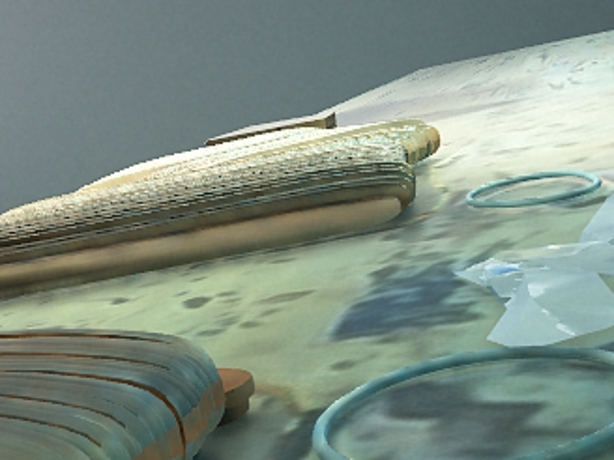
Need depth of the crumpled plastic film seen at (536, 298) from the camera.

20.3 centimetres.

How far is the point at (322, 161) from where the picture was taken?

It's about 41.3 centimetres away.

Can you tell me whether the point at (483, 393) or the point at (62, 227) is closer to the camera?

The point at (483, 393) is closest.

